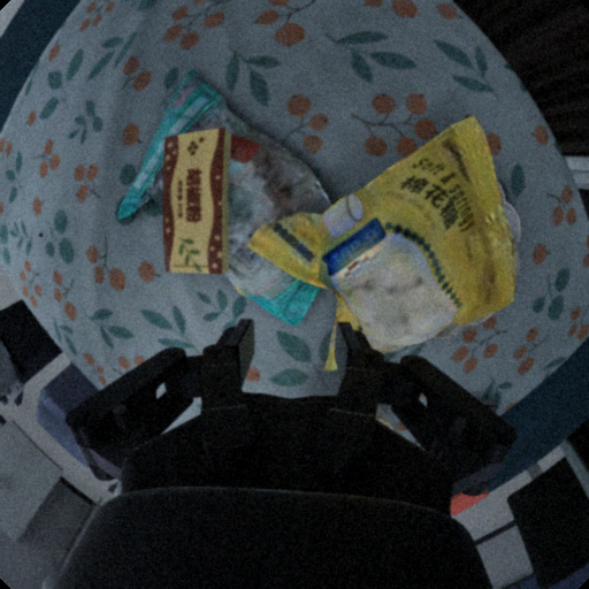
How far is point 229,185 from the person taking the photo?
0.215 metres

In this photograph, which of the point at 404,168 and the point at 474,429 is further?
the point at 404,168

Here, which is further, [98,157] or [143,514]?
[98,157]

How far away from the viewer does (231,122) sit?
211 millimetres

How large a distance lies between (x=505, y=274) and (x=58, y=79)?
57.6cm

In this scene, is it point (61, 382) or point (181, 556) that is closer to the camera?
point (181, 556)

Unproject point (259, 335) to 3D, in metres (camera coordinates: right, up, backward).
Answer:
(-0.038, -0.044, -0.301)

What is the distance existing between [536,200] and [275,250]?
290mm

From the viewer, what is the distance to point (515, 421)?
1.081ft

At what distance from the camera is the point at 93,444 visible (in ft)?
0.198

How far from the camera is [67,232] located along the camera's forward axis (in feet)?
0.907

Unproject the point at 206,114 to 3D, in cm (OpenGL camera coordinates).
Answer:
(-7.9, 16.1, -20.8)

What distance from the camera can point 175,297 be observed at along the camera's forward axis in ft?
0.964

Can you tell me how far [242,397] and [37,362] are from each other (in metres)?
0.738

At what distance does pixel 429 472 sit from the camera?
5.2cm

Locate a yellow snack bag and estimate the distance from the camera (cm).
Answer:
[415, 230], 19.2 cm

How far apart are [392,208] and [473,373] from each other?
0.249 meters

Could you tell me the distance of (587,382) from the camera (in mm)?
296
